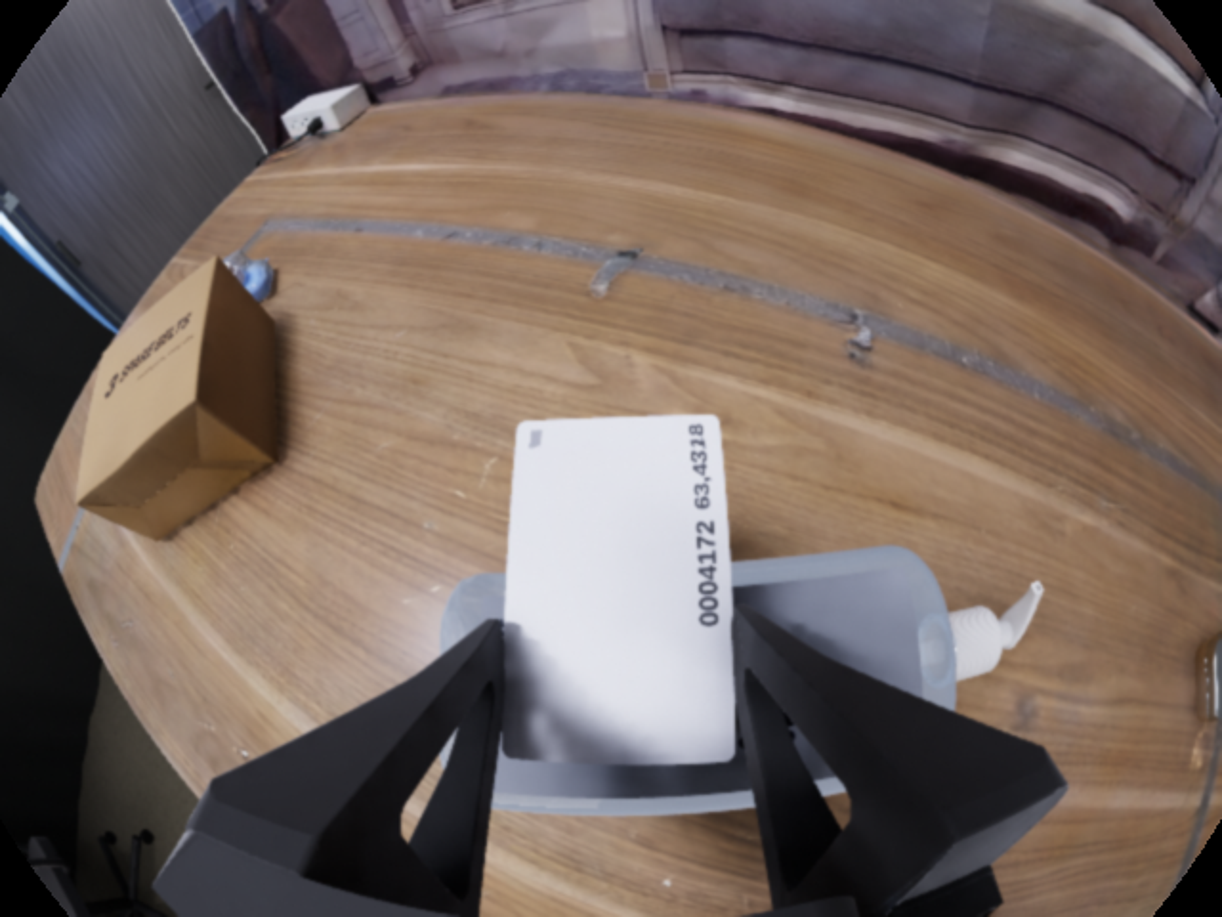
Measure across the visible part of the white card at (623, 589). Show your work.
True span: about 5.4 cm
Edges: (506, 589), (731, 589)
Apparent span = 731 - 506 = 225 px
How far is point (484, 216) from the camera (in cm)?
36.0
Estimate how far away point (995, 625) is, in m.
0.151
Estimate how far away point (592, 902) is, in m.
0.163
